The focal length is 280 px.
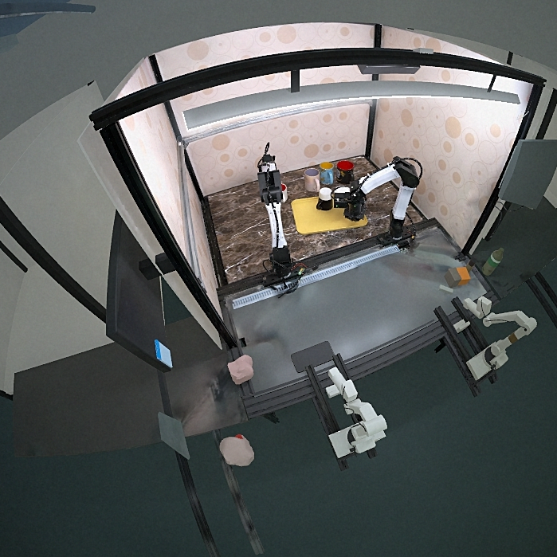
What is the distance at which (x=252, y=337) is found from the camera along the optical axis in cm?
111.7

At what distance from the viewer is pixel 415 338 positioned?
102.9 cm

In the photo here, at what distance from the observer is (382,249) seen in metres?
1.296

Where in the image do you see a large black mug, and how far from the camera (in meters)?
(345, 167), 1.599 meters

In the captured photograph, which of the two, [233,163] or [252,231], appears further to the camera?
[233,163]

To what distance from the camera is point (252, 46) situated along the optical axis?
104.5 centimetres

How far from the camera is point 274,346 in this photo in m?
1.087

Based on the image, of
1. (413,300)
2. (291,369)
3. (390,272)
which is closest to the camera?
(291,369)

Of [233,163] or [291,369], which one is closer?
[291,369]

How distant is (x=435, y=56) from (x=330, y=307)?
973mm

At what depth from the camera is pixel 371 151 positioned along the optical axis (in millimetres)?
1769

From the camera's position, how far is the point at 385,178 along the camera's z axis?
104.0cm

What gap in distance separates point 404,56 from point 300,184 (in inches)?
49.94

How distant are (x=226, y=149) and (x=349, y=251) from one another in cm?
92.3

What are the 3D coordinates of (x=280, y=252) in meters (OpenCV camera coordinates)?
(0.010, -0.109, 1.151)

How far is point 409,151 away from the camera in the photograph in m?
1.383

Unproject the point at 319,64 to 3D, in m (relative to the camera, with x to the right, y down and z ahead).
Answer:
(0.067, -0.357, 0.365)

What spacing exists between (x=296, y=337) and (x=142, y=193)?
2.692ft
